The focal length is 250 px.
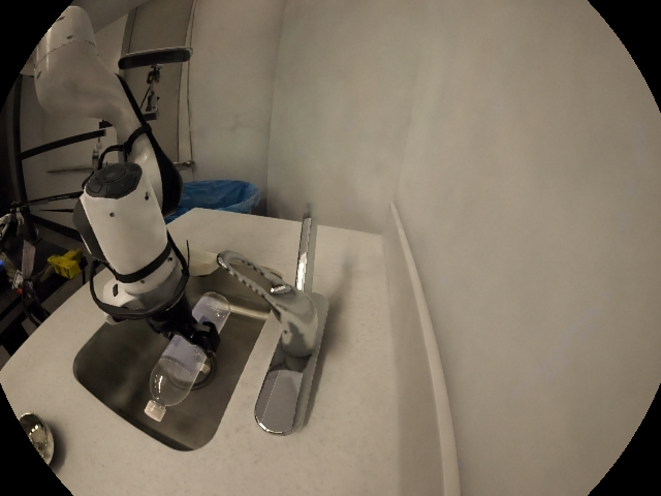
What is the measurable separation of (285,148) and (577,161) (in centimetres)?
112.5

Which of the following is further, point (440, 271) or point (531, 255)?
point (440, 271)

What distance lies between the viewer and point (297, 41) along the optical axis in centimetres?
81.4

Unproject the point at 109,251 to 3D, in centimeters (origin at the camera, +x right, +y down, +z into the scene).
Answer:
(-22.8, 0.4, 18.2)

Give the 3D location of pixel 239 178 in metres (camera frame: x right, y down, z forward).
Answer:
(-0.520, -0.397, 1.296)

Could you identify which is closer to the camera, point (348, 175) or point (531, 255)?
point (531, 255)

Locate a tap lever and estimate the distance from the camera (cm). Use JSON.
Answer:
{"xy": [290, 298], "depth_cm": 26.6}

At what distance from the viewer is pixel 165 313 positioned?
0.270 metres

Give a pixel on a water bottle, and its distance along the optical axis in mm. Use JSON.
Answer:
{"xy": [180, 366], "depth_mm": 311}

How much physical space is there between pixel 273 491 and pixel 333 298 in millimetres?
327

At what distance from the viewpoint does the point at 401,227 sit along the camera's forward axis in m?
0.503

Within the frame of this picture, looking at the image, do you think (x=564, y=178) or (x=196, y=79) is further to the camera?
(x=196, y=79)

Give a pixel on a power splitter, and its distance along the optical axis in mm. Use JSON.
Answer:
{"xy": [57, 262], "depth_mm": 299}

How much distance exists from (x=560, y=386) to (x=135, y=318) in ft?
1.204

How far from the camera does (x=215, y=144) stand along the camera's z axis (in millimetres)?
1214

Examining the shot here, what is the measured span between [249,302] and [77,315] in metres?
0.398

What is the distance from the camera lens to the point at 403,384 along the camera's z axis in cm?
26.2

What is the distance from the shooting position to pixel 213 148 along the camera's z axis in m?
1.227

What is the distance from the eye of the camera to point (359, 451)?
203mm

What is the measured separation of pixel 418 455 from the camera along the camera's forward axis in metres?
0.157
